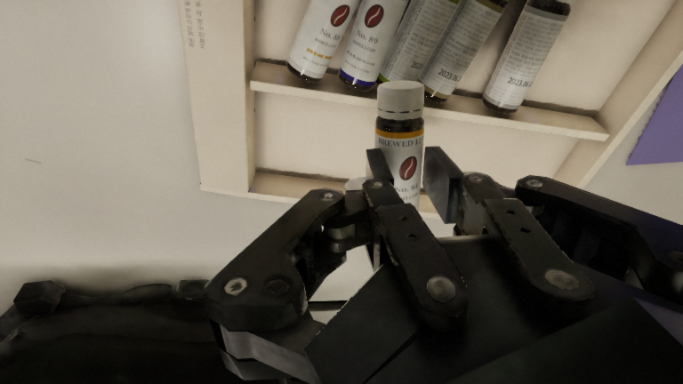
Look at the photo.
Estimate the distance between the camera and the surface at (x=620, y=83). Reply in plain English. Around 0.231 metres.
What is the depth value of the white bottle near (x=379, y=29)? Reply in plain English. 0.185 metres or so.
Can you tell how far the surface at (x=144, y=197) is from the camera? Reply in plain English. 0.290 metres from the camera.
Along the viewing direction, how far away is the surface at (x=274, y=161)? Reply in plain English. Looks like 0.267 metres.
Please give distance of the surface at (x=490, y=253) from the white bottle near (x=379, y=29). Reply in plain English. I get 0.140 metres.
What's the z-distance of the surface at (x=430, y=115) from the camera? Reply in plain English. About 0.219 metres.
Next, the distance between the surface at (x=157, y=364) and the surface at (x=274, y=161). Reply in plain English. Roughly 0.240 metres.
